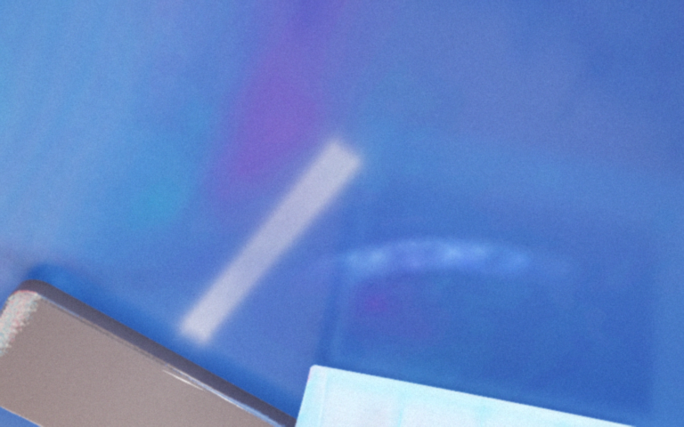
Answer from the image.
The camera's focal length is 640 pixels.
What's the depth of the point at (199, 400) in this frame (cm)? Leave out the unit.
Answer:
22.3
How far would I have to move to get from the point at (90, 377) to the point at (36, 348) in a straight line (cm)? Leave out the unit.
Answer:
2.1
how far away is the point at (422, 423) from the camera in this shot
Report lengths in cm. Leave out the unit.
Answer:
21.4
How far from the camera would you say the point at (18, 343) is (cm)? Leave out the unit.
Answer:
21.7
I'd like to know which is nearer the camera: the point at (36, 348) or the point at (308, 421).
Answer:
point at (308, 421)
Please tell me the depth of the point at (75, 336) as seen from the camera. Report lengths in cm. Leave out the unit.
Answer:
21.1
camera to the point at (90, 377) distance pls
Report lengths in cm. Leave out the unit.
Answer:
22.3
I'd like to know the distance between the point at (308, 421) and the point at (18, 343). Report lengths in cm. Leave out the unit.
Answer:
12.5
